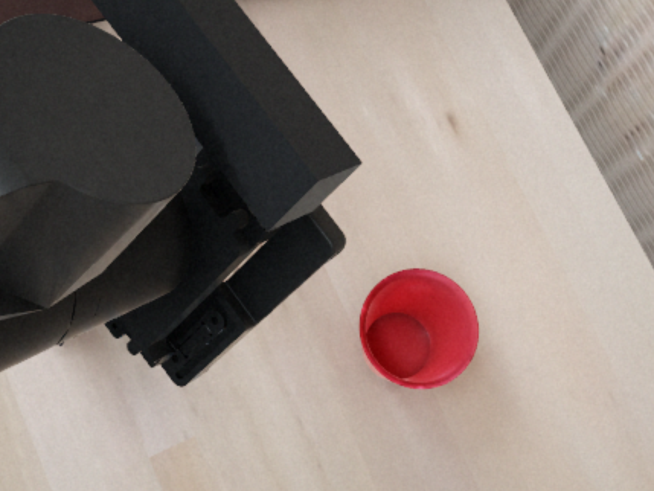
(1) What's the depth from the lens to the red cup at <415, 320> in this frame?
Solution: 671 millimetres.
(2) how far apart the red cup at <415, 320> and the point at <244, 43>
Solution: 422 millimetres.
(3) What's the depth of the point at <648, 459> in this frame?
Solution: 668 millimetres.
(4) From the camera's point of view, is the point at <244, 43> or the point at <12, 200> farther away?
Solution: The point at <244, 43>.
